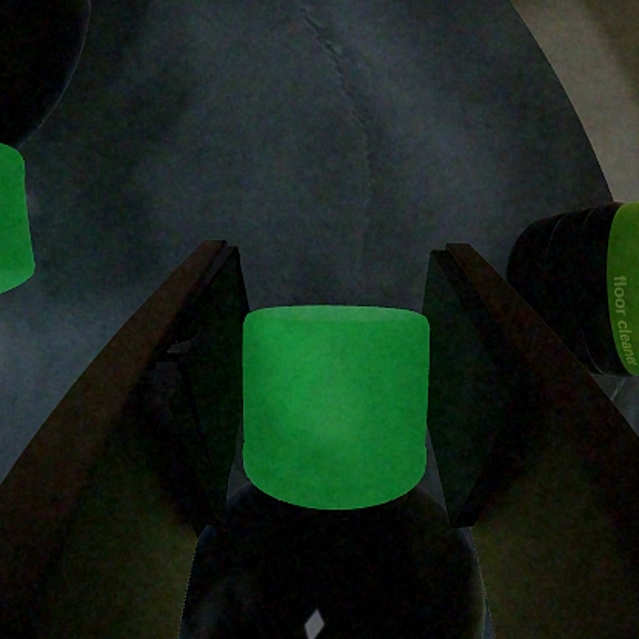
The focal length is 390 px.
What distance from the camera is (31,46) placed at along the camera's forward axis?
46mm

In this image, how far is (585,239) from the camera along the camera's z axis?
106 millimetres

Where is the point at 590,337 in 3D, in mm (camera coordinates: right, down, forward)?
(90, 7, 106)

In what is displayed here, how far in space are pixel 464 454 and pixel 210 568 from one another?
0.143 feet

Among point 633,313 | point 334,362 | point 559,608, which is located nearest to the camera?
point 559,608

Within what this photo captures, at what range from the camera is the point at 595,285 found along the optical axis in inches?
3.95

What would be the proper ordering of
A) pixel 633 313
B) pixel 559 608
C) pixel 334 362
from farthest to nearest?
pixel 633 313
pixel 334 362
pixel 559 608

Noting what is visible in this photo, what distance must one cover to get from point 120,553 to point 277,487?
2.6 centimetres

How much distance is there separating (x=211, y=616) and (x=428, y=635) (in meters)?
0.03

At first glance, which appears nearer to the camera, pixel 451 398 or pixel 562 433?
pixel 562 433

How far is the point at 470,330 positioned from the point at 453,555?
0.130 feet

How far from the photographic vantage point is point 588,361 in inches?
4.50

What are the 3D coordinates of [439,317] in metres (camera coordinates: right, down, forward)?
(0.018, 0.000, 0.055)

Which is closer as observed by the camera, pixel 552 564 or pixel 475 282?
pixel 552 564

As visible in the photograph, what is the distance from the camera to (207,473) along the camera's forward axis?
42 millimetres

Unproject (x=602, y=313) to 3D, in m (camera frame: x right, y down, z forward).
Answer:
(0.090, -0.001, 0.099)

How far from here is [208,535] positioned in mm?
59

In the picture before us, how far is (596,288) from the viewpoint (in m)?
0.10

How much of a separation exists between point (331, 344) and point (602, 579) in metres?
0.04

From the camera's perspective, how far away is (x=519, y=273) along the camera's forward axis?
13.2 centimetres

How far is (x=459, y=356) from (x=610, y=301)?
89 mm

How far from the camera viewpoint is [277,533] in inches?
2.03

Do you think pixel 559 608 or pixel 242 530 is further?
pixel 242 530
